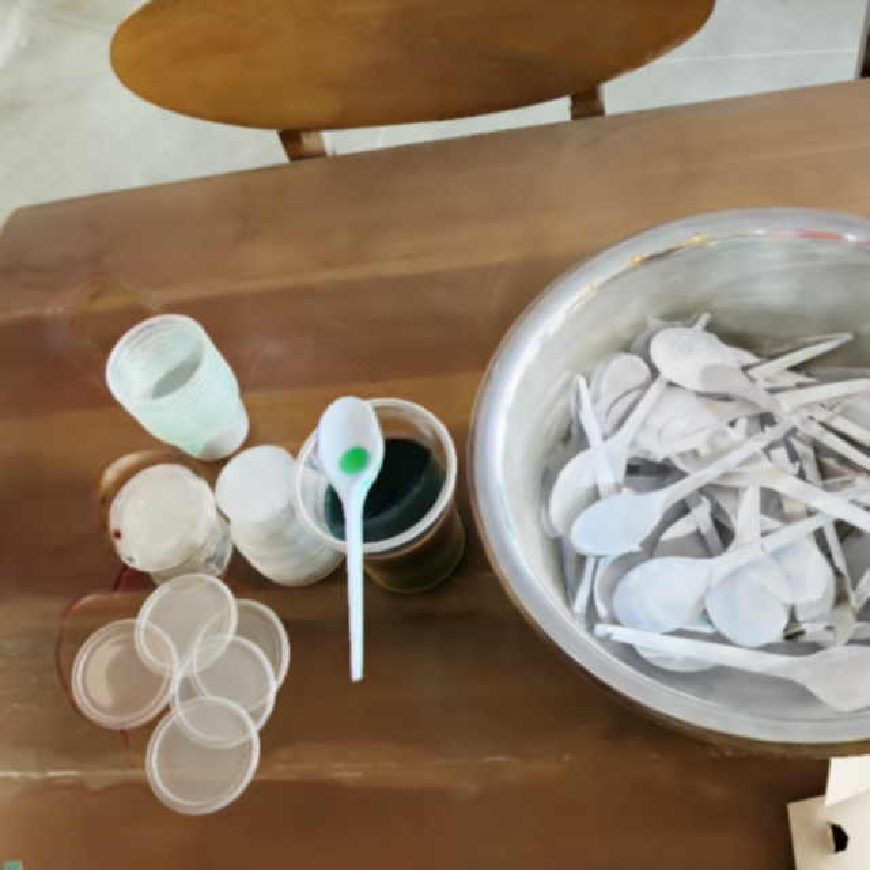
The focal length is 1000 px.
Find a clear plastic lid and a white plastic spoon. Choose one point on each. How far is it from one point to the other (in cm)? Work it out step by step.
Clear plastic lid: pixel (212, 768), depth ≈ 58.9 cm
White plastic spoon: pixel (823, 500), depth ≈ 54.1 cm
Gap across the image ≈ 37.8 cm
Depth gap = 58.9 − 54.1 = 4.8 cm
Total distance = √(gap across the image² + depth gap²) = √(37.8² + 4.8²) = 38.1 cm
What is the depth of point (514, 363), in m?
0.549
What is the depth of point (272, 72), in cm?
82.6
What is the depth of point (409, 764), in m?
0.573
